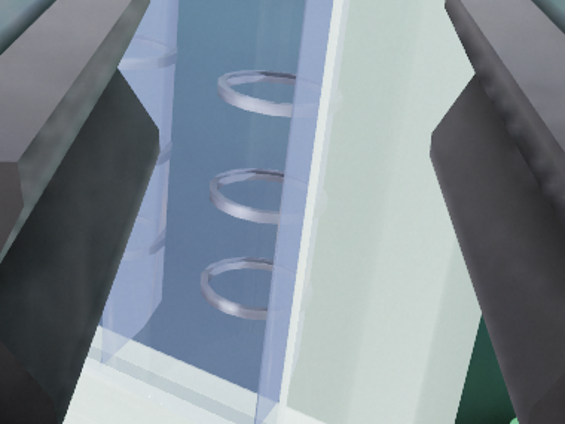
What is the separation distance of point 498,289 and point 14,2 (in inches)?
2.08

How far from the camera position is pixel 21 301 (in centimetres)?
6.4

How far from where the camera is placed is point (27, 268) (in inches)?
2.62

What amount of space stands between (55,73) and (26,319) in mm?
19

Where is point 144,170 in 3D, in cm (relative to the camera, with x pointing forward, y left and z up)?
(9.9, 1.6, 0.5)

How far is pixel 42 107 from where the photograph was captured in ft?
0.202

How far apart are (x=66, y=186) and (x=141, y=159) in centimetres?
2.1

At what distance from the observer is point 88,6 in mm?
88

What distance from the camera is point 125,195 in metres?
0.090

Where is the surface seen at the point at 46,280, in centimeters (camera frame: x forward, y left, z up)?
(6.8, 1.9, -0.5)

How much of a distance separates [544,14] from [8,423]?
0.207 ft

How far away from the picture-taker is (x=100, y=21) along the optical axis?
83 mm

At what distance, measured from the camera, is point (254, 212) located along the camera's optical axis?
0.186 m

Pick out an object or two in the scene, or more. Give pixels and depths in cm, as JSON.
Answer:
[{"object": "silvery ring", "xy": [256, 313], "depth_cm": 19.5}]

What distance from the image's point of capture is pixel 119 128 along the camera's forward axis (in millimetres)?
97
